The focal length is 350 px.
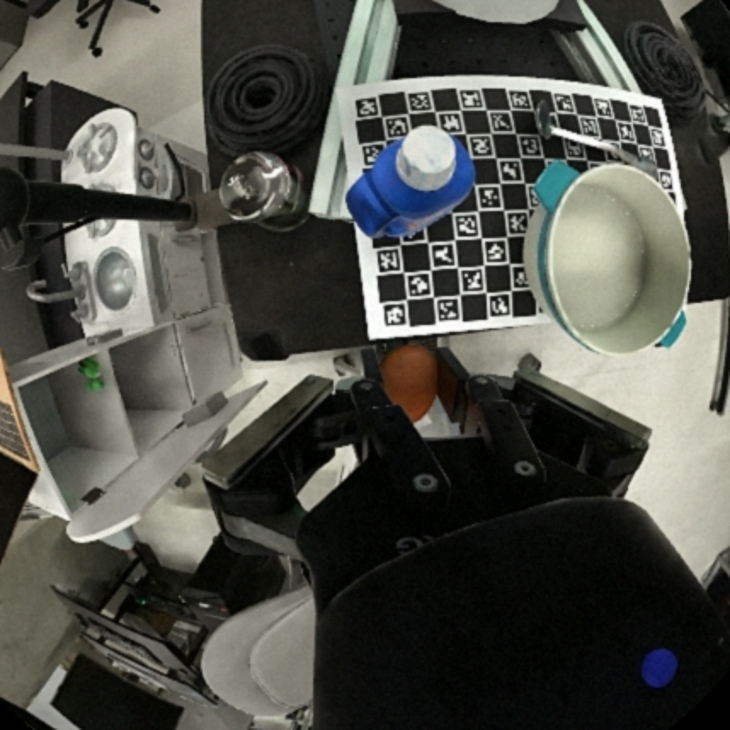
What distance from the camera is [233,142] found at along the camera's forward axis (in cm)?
24.8

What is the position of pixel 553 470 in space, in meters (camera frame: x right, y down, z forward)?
(0.053, 0.030, 0.084)

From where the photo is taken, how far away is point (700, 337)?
98.0 centimetres

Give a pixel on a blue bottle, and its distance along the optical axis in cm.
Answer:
[371, 199], 14.7 cm

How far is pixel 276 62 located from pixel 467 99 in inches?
7.12

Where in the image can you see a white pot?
(598, 240)

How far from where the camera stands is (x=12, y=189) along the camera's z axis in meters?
0.087

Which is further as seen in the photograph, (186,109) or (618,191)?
(186,109)

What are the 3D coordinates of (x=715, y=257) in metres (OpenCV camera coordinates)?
(0.421, -0.115, 0.247)

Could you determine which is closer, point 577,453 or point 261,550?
point 261,550

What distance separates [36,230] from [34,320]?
0.286 m

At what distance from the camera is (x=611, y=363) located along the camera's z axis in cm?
106.2

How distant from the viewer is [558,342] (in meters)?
1.063

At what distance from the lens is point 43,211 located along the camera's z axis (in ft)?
0.385

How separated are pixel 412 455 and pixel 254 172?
22.8 centimetres

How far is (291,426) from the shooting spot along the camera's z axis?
101 mm

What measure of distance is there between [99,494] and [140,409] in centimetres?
43.5

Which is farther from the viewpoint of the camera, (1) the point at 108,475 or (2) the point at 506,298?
(1) the point at 108,475

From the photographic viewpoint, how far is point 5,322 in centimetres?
63.9
